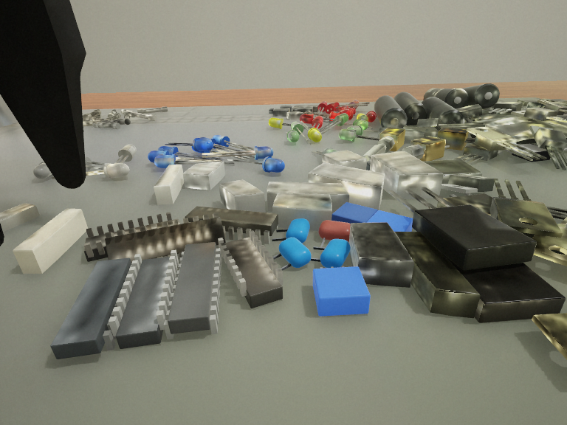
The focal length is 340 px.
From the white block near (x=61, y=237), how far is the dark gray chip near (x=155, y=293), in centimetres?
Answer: approximately 3.9 cm
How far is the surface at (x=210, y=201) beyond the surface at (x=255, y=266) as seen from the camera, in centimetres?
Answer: approximately 4.0 cm
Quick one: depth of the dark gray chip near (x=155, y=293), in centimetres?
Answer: approximately 7.0 cm
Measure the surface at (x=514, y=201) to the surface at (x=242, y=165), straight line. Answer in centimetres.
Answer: approximately 10.0 cm
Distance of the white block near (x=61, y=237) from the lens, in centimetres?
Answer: approximately 9.0 cm
